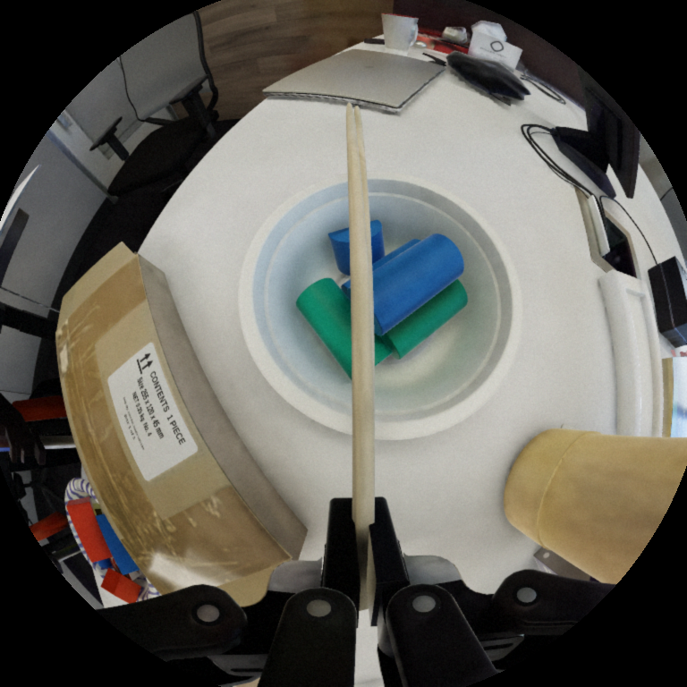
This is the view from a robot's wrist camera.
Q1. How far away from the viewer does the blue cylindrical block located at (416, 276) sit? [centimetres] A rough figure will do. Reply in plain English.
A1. Relative to the camera, the blue cylindrical block located at (416, 276) sits at a depth of 12 centimetres.

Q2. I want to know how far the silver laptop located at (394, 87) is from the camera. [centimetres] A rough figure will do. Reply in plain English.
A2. From the lens, the silver laptop located at (394, 87) is about 23 centimetres away.

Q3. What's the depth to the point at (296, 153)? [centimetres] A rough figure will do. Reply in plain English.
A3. Measured from the camera, the point at (296, 153) is 22 centimetres away.

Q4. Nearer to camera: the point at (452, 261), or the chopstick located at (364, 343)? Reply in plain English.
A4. Weighing the point at (452, 261) against the chopstick located at (364, 343) for camera distance, the nearer is the chopstick located at (364, 343).

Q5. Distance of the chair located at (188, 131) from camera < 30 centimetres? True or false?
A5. False.

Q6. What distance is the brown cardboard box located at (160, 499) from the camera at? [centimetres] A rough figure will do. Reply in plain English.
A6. The brown cardboard box located at (160, 499) appears at a camera distance of 10 centimetres.

